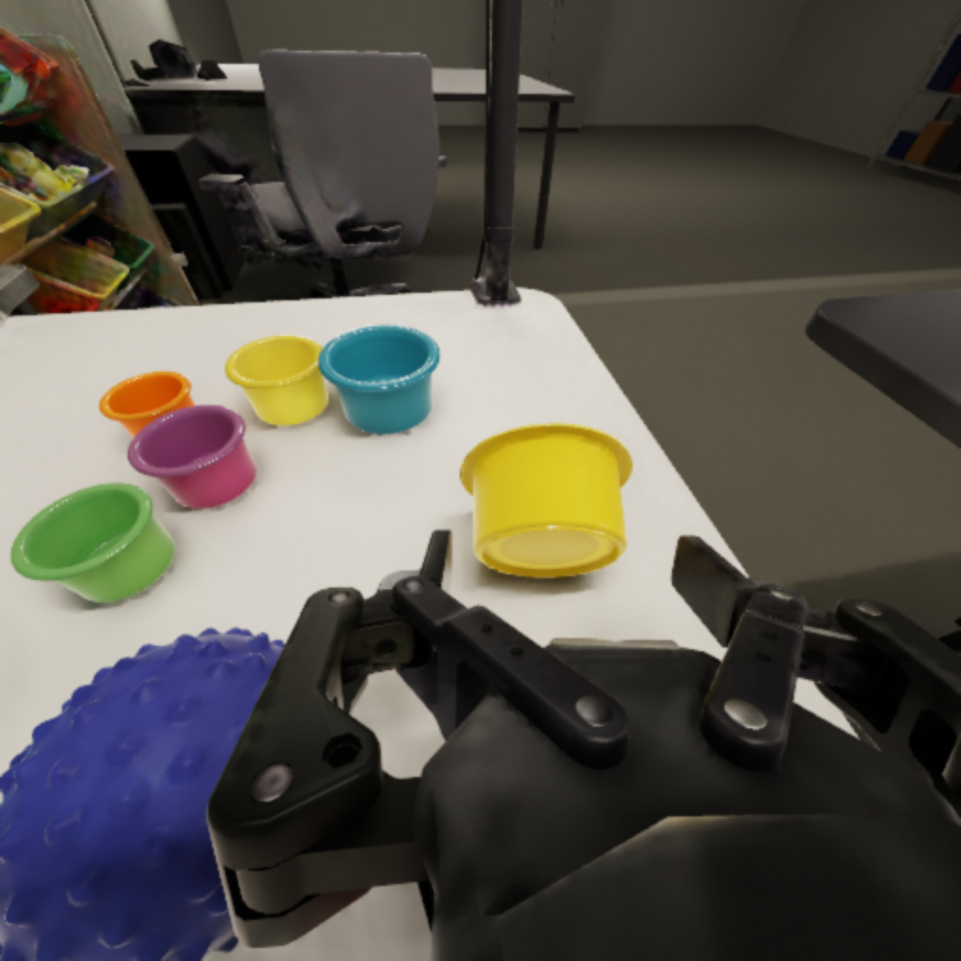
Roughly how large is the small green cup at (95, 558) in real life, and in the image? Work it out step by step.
True size ≈ 5.8 cm
Edges: (62, 497), (118, 600)
Size in the image = √((118 - 62)² + (600 - 497)²) = 117 px
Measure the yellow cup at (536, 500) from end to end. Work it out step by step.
True size ≈ 6.6 cm
Edges: (472, 500), (621, 500)
Size in the image = 621 - 472 = 149 px
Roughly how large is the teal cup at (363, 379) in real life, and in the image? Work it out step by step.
True size ≈ 6.8 cm
Edges: (326, 379), (431, 379)
Size in the image = 431 - 326 = 105 px
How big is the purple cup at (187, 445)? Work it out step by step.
True size ≈ 6.2 cm
Edges: (177, 409), (204, 508)
Size in the image = √((204 - 177)² + (508 - 409)²) = 103 px
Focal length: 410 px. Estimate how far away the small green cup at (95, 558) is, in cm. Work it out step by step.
Distance from the camera = focal length × true size / size in the image = 410 × 5.8 / 117 = 20.3 cm
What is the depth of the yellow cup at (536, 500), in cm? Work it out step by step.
Distance from the camera = focal length × true size / size in the image = 410 × 6.6 / 149 = 18.2 cm
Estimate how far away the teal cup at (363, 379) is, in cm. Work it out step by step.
Distance from the camera = focal length × true size / size in the image = 410 × 6.8 / 105 = 26.6 cm
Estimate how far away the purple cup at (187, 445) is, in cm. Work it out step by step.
Distance from the camera = focal length × true size / size in the image = 410 × 6.2 / 103 = 24.7 cm
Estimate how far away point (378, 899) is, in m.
0.140
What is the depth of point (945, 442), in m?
1.238
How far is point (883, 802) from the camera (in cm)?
6.1
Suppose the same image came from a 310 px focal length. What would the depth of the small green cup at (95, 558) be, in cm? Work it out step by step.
Distance from the camera = focal length × true size / size in the image = 310 × 5.8 / 117 = 15.4 cm
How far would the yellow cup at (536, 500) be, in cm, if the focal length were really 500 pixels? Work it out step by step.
Distance from the camera = focal length × true size / size in the image = 500 × 6.6 / 149 = 22.1 cm
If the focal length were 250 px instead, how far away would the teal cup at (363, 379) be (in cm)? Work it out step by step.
Distance from the camera = focal length × true size / size in the image = 250 × 6.8 / 105 = 16.2 cm
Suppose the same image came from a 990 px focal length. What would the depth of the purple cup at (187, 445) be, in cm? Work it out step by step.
Distance from the camera = focal length × true size / size in the image = 990 × 6.2 / 103 = 59.6 cm
